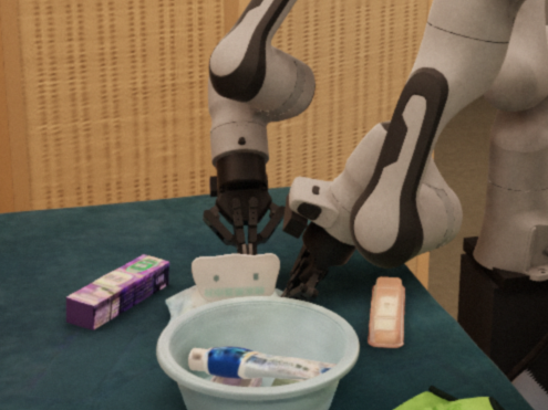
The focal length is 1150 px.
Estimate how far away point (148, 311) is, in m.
1.758
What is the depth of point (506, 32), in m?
1.466
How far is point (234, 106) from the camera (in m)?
1.764
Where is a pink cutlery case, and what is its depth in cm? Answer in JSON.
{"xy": [392, 287], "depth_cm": 180.3}
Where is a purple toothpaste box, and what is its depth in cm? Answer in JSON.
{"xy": [104, 306], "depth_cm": 170.1}
